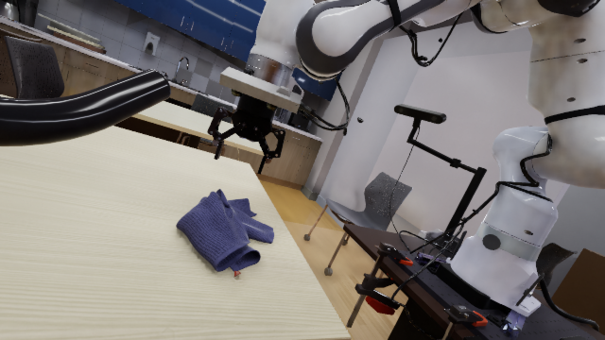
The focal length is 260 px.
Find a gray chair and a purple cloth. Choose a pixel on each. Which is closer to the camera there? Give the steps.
Gray chair: at (32, 84), depth ≈ 128.2 cm
Purple cloth: at (209, 232), depth ≈ 44.7 cm
Compare the depths: 44.7 < 128.2
Answer: purple cloth
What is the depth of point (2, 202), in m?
0.39
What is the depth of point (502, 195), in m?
0.57
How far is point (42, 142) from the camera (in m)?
0.07
